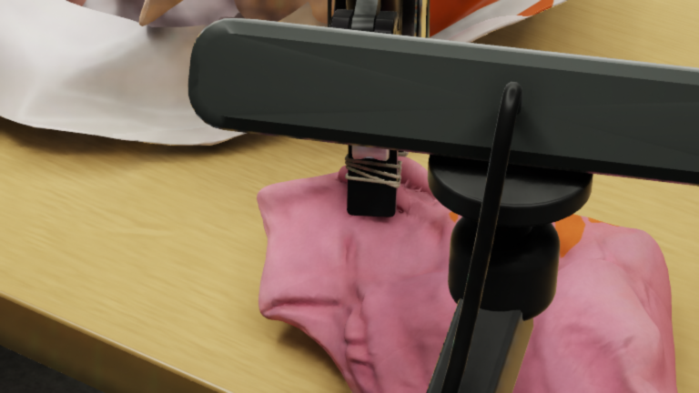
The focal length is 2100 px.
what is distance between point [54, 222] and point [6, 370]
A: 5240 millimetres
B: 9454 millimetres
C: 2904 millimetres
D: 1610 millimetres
D

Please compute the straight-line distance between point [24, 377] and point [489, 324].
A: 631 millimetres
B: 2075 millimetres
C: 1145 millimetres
B

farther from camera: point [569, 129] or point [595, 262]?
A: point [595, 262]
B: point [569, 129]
A

